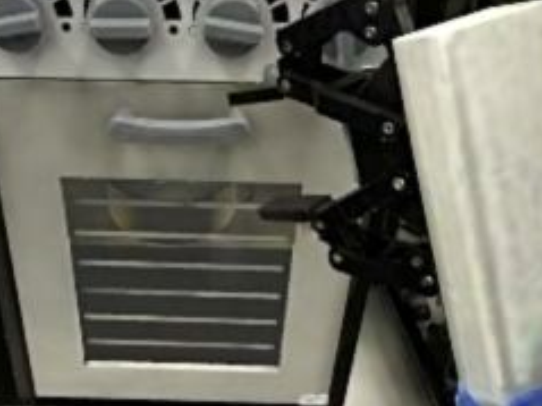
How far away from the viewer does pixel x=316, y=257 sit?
0.543 m
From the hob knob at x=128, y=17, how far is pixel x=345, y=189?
0.210 m
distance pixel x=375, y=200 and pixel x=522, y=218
0.119 m
